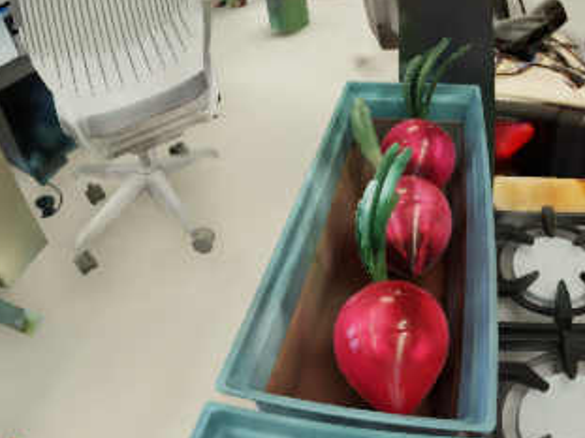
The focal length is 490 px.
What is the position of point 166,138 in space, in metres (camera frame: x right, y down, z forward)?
(-0.320, -0.202, 1.195)

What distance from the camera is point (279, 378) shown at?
20.6 cm

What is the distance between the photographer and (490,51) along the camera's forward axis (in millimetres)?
368

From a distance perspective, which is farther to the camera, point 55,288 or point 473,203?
point 55,288

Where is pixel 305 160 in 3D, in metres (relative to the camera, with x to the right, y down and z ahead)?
(0.044, -0.195, 1.619)

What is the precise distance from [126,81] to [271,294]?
94.7cm

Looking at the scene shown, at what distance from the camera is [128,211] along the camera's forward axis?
5.060ft

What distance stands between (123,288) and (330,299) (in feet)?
3.69

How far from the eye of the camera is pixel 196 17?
1059 millimetres

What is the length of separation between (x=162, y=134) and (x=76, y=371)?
62.2cm

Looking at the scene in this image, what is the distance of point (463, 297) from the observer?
0.730 ft

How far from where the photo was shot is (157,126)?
1.17 m

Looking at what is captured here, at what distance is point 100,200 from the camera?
63.03 inches

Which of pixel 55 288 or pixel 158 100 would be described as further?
pixel 55 288

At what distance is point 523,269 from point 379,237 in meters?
0.22

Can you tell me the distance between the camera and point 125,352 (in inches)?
43.24

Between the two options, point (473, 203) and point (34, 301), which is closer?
point (473, 203)
